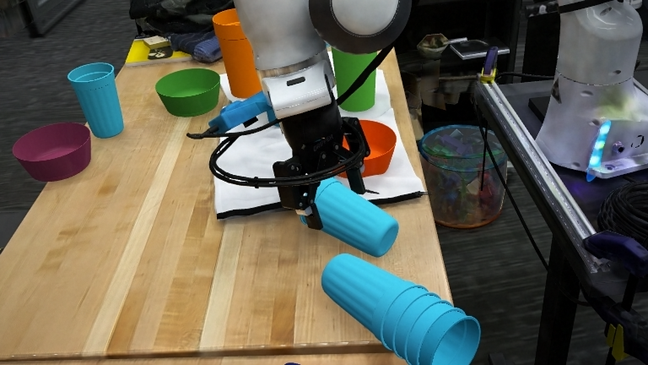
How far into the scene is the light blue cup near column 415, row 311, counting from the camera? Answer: approx. 0.60 m
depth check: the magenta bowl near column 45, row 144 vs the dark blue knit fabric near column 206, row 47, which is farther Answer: the dark blue knit fabric
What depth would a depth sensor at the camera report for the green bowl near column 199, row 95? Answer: approx. 1.09 m
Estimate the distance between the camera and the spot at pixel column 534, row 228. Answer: approx. 2.38 m
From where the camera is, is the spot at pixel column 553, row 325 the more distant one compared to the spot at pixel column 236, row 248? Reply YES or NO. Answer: YES
